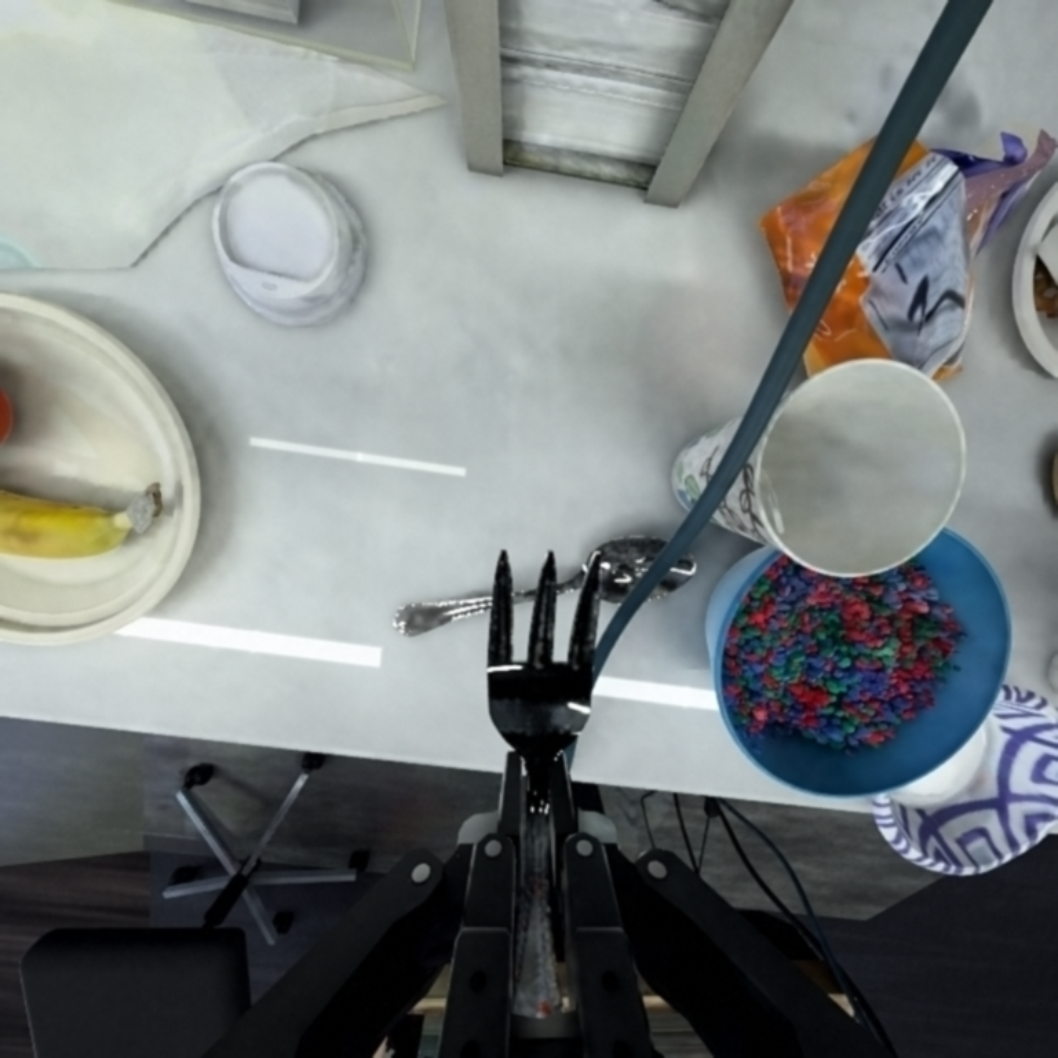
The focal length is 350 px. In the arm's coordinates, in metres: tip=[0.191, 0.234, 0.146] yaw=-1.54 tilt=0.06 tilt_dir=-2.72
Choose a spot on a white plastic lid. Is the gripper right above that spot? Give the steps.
White plastic lid: pixel (302, 276)
Where the gripper would land: (529, 635)
Offset right in the picture ≈ -0.144 m
Offset up in the picture ≈ 0.245 m
Picture right, in the arm's axes = (cos(yaw), sin(yaw)) = (cos(-1.54), sin(-1.54)) = (0.031, -1.000)
Picture up, in the arm's axes = (-sin(yaw), cos(yaw)) = (1.000, 0.031)
Move = offset right × picture right + offset up × picture up = -0.144 × (0.031, -1.000) + 0.245 × (1.000, 0.031) = (0.241, 0.152) m
Goal = tip + move = (0.191, 0.234) + (0.241, 0.152) = (0.432, 0.386) m
Distance to move = √(0.241² + 0.152²) = 0.285 m
Lined up (within 0.02 m)? 0.285 ≥ 0.02, so no
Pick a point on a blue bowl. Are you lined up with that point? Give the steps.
Blue bowl: pixel (962, 707)
Where the gripper would land: (529, 635)
Offset right in the picture ≈ 0.269 m
Offset up in the picture ≈ -0.022 m
Picture right, in the arm's axes = (cos(yaw), sin(yaw)) = (cos(-1.54), sin(-1.54)) = (0.031, -1.000)
Picture up, in the arm's axes = (-sin(yaw), cos(yaw)) = (1.000, 0.031)
Move = offset right × picture right + offset up × picture up = 0.269 × (0.031, -1.000) + (-0.022) × (1.000, 0.031) = (-0.014, -0.270) m
Goal = tip + move = (0.191, 0.234) + (-0.014, -0.270) = (0.177, -0.036) m
Distance to move = √((-0.014)² + (-0.270)²) = 0.270 m
Lined up (within 0.02 m)? 0.270 ≥ 0.02, so no
